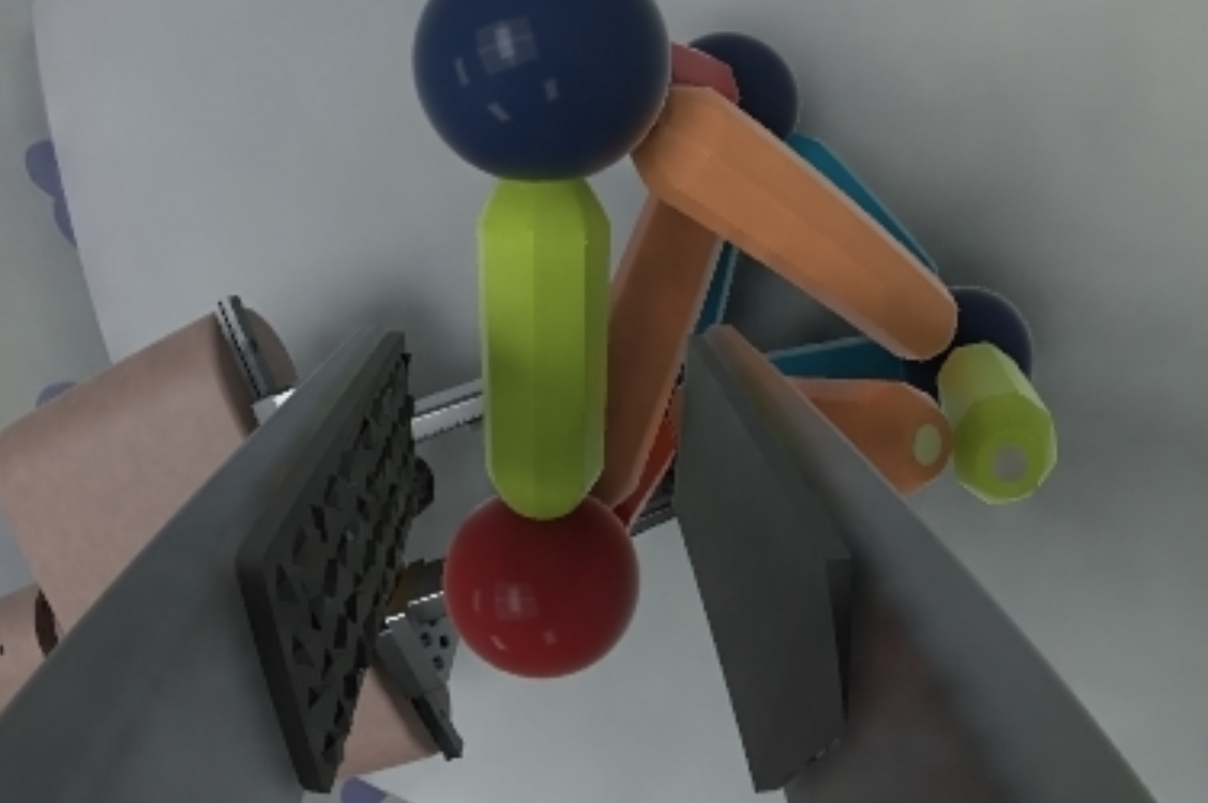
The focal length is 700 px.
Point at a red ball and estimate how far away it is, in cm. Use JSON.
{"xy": [525, 615], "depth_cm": 10.1}
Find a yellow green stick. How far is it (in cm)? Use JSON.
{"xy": [1016, 425], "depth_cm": 8.4}
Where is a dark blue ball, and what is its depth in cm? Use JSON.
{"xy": [583, 36], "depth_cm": 6.9}
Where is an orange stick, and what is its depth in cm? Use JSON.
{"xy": [701, 146], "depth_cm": 8.9}
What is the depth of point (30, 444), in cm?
17.2
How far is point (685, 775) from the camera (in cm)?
26.5
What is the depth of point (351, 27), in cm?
22.2
